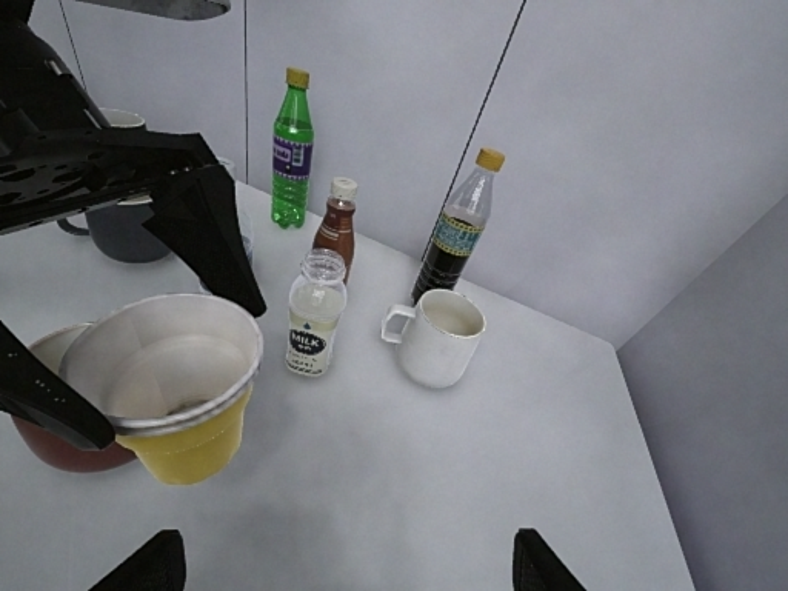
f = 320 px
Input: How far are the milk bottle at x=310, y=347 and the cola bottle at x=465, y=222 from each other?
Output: ~236 mm
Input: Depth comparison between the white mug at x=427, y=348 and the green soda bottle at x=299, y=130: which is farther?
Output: the green soda bottle
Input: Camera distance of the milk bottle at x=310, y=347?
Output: ~322 mm
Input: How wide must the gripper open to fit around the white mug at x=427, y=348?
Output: ~111 mm
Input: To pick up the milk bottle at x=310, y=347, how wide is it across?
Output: ~49 mm
